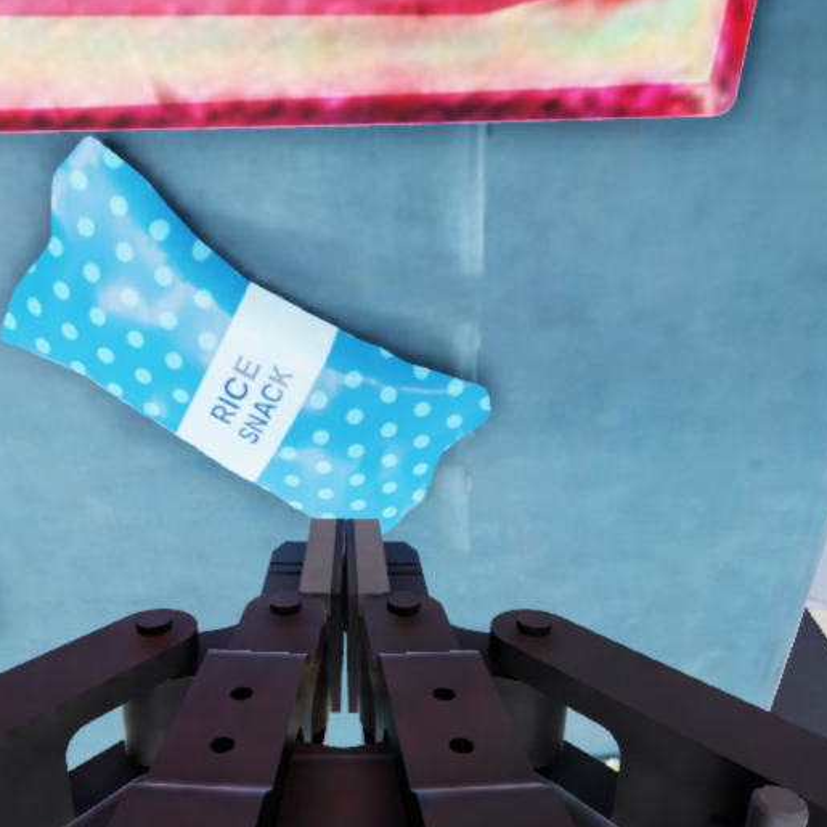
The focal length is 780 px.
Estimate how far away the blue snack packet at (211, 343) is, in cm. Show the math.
True span ≈ 12.2 cm
Opposite edges: (50, 240), (429, 483)
Span in pixels = √((429 − 50)² + (483 − 240)²) = 450 px
Distance = focal length × true span ÷ span in pixels = 780 × 12.2 ÷ 450 = 21.1 cm
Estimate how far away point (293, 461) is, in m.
0.220
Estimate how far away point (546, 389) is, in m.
0.224
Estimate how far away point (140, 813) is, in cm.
6.4
